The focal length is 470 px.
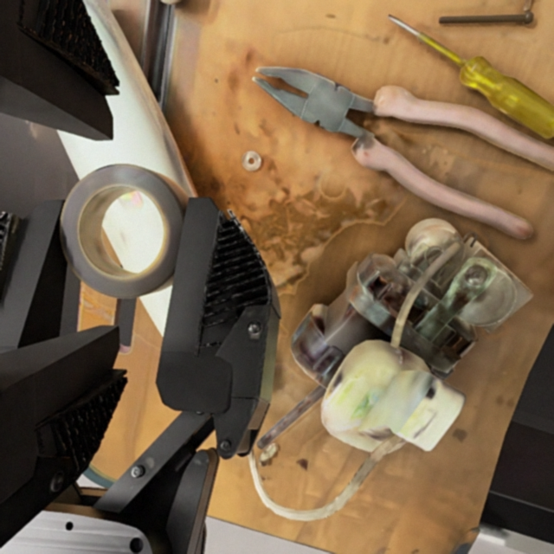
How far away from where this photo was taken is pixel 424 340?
11.27 inches

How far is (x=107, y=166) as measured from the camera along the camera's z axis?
0.20m

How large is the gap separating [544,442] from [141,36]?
1.02 metres

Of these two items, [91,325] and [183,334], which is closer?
[183,334]

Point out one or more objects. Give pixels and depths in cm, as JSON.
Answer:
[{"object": "cream white cable", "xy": [372, 459], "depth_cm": 23.7}, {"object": "tape roll", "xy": [77, 248], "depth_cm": 19.9}, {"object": "dark metal pin", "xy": [528, 16], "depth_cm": 27.9}, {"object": "pink handled pliers", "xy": [322, 92], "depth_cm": 30.0}, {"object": "yellow handled screwdriver", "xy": [522, 106], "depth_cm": 28.5}, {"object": "motor assembly", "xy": [405, 365], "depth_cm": 26.4}]

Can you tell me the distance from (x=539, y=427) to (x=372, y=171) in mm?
526

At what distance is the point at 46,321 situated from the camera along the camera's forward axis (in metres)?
0.19

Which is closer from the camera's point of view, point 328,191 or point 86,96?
point 86,96

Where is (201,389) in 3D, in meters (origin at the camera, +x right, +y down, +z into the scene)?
(-0.026, 0.038, 0.160)

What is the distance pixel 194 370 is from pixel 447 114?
0.23 meters

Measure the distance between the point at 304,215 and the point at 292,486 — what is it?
9.94 inches

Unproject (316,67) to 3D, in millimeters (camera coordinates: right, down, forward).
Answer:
(26, -138, 311)

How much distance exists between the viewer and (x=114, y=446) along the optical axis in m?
0.45

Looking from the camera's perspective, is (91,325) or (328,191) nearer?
(328,191)

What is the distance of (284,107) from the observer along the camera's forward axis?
0.32 meters

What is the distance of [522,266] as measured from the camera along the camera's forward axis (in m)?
0.34

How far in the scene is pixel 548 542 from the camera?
0.92 m

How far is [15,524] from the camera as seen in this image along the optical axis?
0.380 ft
